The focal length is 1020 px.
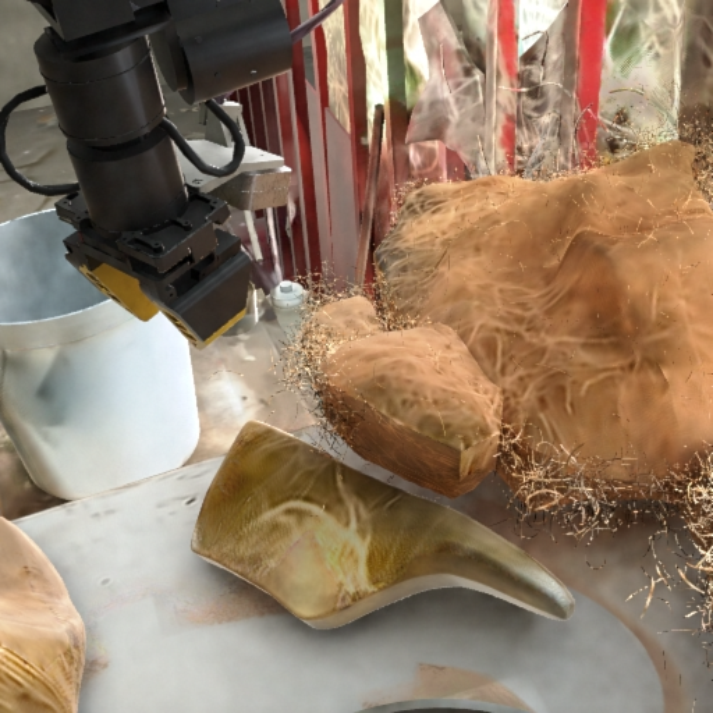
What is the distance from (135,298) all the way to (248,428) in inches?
4.72

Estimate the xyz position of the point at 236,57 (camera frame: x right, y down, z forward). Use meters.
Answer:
(-0.063, -0.156, 0.534)

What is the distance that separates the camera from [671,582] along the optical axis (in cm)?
57.5

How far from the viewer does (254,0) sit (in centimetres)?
52.3

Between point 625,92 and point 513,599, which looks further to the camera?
point 625,92

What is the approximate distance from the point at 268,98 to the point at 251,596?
1.349 meters

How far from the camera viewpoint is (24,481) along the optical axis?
3.451ft

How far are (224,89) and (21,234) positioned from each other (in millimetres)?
540

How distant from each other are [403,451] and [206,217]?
0.171m

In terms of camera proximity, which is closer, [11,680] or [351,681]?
[11,680]

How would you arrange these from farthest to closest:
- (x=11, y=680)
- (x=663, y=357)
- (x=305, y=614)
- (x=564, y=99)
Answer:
(x=564, y=99)
(x=305, y=614)
(x=663, y=357)
(x=11, y=680)

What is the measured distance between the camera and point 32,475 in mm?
1026

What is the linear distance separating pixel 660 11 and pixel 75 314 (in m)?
0.525

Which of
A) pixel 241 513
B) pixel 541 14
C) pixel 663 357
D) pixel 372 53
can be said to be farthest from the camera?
pixel 372 53

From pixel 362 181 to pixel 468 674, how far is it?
3.084 feet

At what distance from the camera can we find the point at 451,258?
61.5cm

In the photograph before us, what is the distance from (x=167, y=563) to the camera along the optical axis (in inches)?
24.17

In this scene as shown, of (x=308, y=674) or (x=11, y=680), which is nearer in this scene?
(x=11, y=680)

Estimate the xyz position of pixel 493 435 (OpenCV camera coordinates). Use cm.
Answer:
(6.8, 3.9, 50.6)

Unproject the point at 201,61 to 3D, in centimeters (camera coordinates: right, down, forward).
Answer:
(-8.0, -15.2, 52.7)

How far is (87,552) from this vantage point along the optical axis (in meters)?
0.626

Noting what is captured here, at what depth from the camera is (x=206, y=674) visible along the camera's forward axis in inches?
21.53

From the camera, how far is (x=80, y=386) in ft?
2.993
